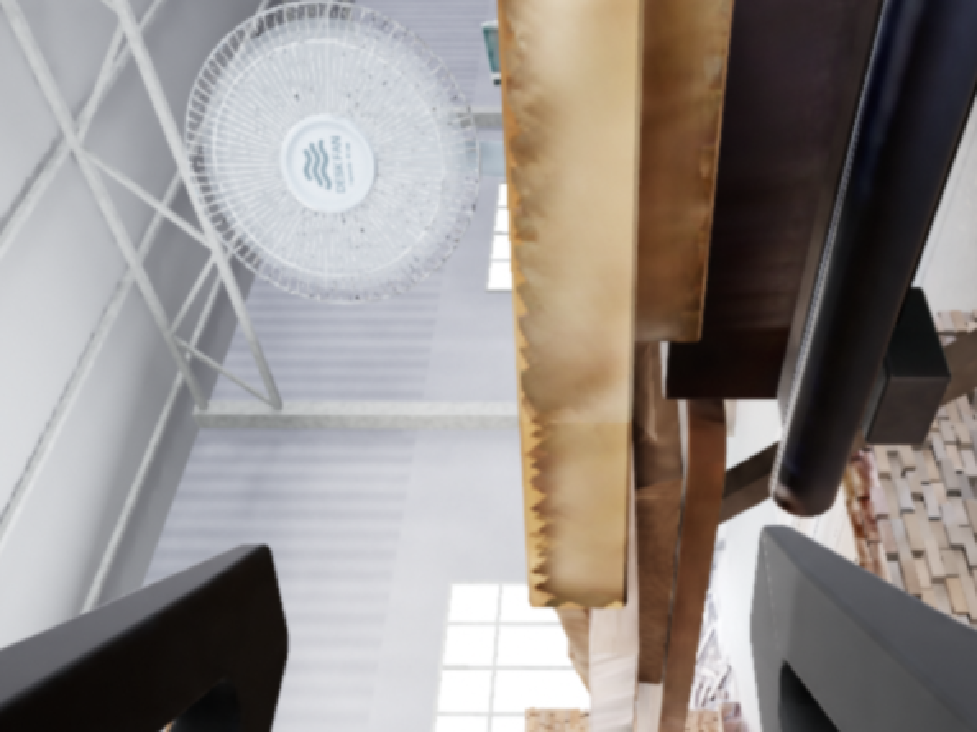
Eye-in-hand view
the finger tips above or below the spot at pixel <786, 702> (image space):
above
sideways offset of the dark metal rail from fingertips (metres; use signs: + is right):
0.098
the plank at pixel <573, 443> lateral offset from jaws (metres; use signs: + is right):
0.005
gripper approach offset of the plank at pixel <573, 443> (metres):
0.080
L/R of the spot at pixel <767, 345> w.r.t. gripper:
right
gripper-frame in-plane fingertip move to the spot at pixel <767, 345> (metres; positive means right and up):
[0.083, -0.090]
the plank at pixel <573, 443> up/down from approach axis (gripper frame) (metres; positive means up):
-0.026
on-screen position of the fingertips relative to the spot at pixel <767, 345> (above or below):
below
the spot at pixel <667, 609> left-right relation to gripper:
right
